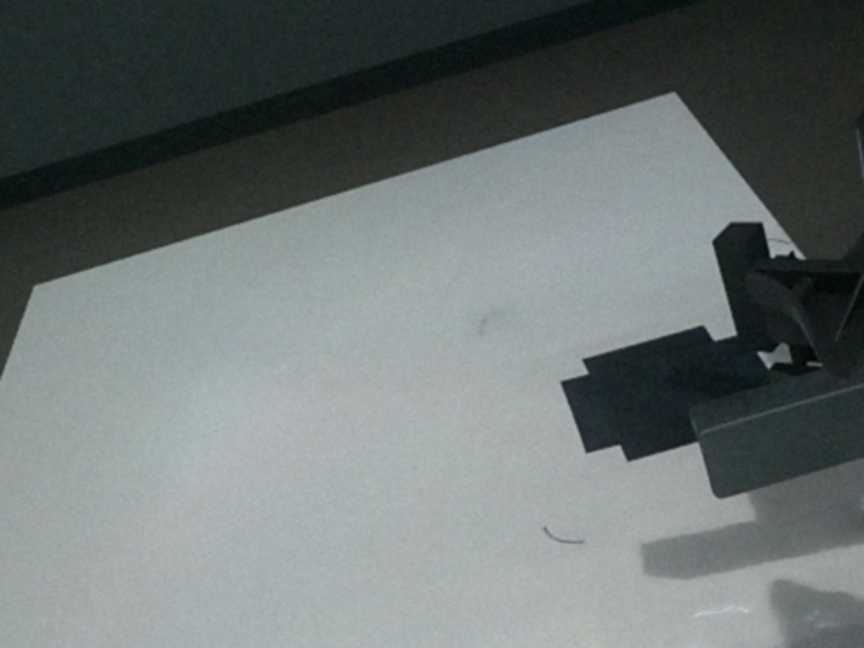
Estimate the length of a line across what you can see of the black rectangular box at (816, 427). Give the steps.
True size ~ 5.6 cm
Edges: (801, 376), (828, 468)
Size in the image = sqrt((828 - 801)**2 + (468 - 376)**2) = 96 px
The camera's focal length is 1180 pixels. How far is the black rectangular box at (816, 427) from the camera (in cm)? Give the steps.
Distance from the camera = focal length * true size / size in the image = 1180 * 5.6 / 96 = 68.8 cm
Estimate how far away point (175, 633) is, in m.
0.848
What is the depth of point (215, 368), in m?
1.132
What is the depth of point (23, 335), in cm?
131.1
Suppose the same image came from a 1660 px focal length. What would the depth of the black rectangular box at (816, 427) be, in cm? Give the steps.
Distance from the camera = focal length * true size / size in the image = 1660 * 5.6 / 96 = 96.8 cm
